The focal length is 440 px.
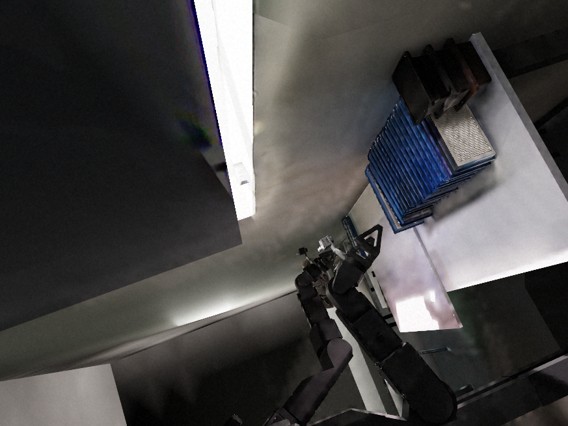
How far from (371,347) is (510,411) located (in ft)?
1.493

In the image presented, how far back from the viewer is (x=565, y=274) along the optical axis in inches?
54.76

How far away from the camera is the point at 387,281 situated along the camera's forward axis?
5.110 ft

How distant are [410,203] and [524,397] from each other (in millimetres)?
631

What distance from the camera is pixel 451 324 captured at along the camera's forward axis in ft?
3.838

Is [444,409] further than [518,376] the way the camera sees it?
No

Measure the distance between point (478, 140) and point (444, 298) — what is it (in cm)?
52.4

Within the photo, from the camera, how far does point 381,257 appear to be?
1.532 meters

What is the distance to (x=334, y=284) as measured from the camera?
1040 mm

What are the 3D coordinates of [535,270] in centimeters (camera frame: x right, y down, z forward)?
(88.3, 20.3, 153.0)

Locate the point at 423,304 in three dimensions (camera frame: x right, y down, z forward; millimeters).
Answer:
(419, 272, 1304)

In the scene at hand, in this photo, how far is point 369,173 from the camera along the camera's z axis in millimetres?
1165

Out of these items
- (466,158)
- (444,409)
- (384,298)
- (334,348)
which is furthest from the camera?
(384,298)

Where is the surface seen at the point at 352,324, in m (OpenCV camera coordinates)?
(0.160, 0.260, 1.022)

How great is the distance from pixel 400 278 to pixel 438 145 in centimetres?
72.9

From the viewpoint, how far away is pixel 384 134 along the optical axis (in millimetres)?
981

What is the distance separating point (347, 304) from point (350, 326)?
1.95 inches

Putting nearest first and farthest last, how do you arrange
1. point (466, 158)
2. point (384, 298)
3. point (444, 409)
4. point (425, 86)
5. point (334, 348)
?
point (425, 86)
point (466, 158)
point (444, 409)
point (334, 348)
point (384, 298)

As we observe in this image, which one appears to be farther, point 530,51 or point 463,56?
point 530,51

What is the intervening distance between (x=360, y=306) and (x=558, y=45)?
2.163 feet

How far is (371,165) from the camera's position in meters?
1.133

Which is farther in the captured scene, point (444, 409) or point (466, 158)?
point (444, 409)

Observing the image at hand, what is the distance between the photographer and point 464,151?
0.764 meters
